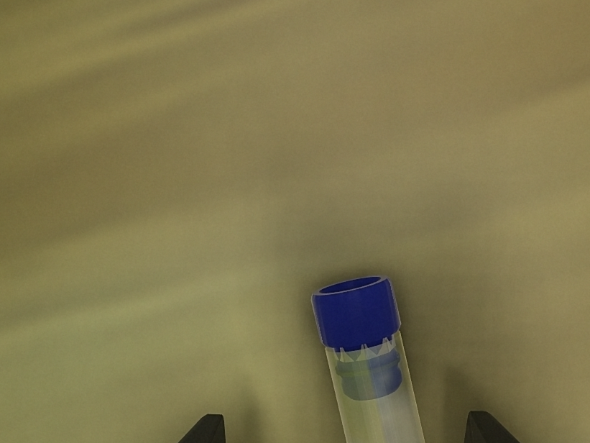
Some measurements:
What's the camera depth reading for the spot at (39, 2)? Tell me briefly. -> Looks like 14.2 centimeters.
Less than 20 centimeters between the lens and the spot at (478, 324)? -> yes
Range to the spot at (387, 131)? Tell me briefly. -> Roughly 13.8 centimeters from the viewpoint.
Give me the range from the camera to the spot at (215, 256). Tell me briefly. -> Approximately 14.1 centimeters.
